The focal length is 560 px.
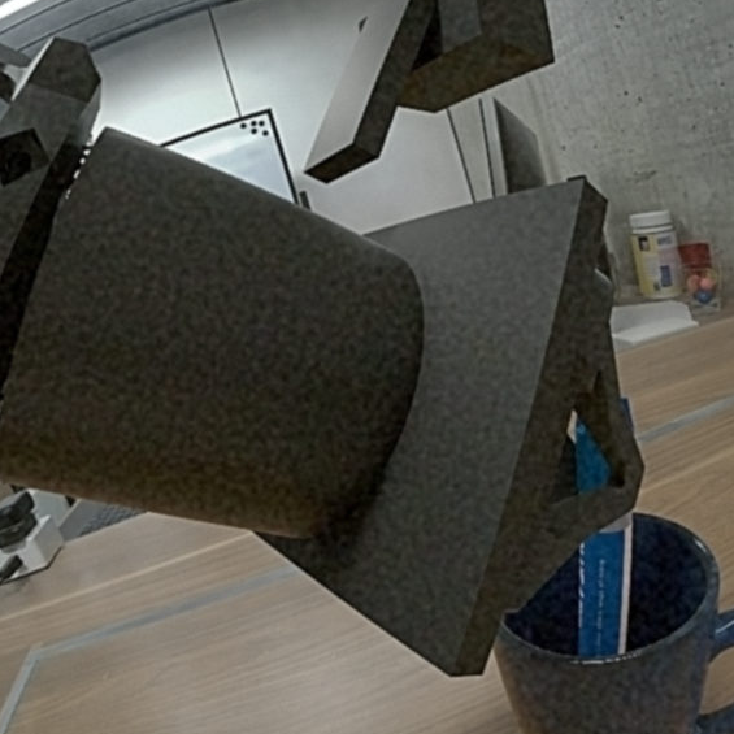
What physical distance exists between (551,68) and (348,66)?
1.713 m

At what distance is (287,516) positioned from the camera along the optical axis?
83 millimetres

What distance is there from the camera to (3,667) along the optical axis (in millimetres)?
394

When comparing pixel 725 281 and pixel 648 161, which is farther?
pixel 648 161

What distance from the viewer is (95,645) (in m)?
0.397

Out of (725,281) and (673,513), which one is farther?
(725,281)

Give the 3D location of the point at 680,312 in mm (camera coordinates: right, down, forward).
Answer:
(656, -139, 1061)

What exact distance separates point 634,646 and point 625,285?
4.921ft

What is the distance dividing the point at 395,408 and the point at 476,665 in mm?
37

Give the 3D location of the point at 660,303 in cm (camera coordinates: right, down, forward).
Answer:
(67.4, -17.1, 117.9)

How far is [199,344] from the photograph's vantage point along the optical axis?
0.065 meters

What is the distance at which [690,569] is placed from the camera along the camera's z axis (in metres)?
0.173

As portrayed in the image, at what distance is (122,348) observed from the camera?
0.198 feet

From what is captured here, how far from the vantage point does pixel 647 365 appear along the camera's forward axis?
66.0 cm

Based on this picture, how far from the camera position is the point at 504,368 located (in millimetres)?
68

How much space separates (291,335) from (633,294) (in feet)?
4.849

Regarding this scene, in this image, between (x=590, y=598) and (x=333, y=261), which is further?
(x=590, y=598)
